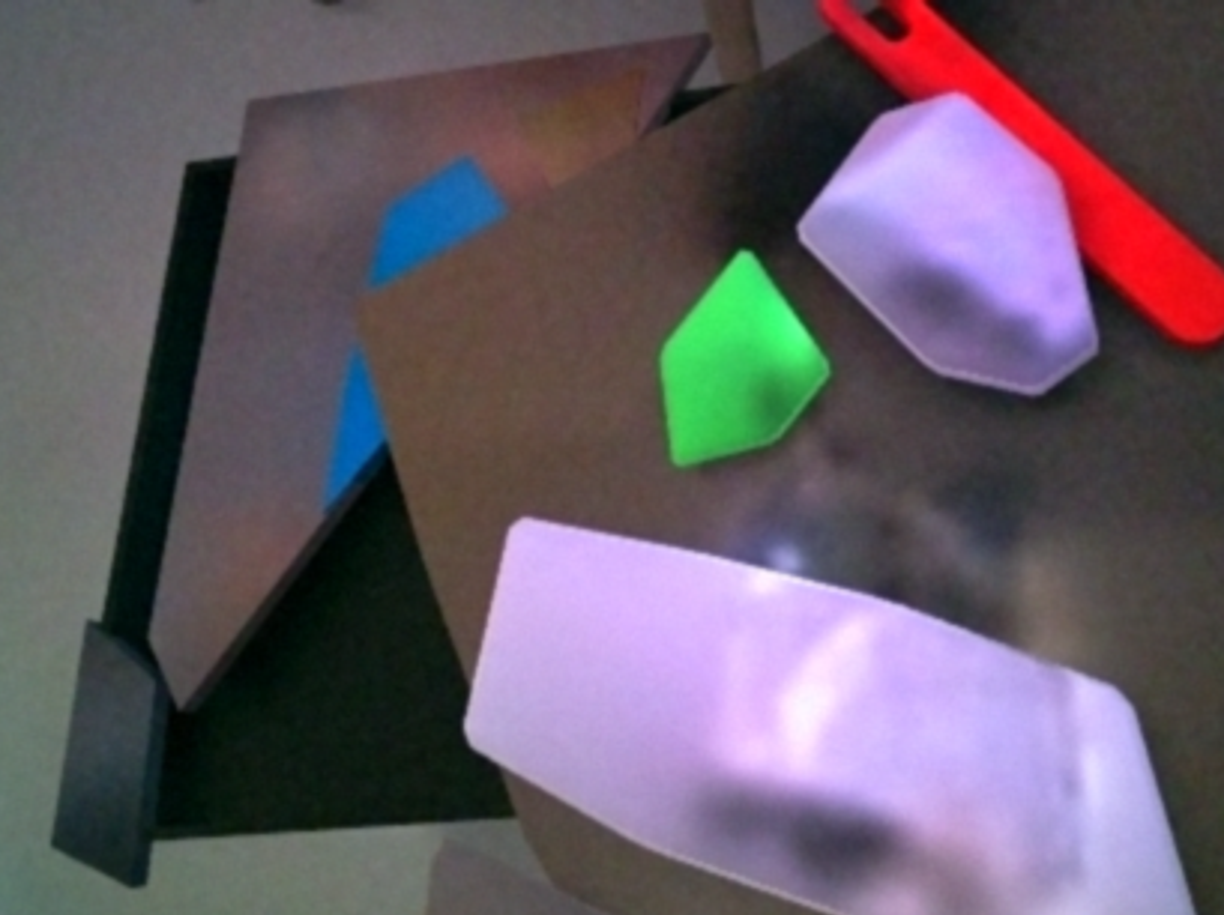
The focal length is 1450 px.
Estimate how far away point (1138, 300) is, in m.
0.43
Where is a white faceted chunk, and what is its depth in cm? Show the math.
Position in the image: (959, 240)
Edge pixels: (859, 143), (1088, 360)
Span in pixels = √((1088 − 859)² + (360 − 143)²) = 315 px
Actual span ≈ 9.4 cm
Distance = focal length × actual span / span in pixels = 1450 × 9.4 / 315 = 43.3 cm
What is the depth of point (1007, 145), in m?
0.43
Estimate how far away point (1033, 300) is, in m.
0.41
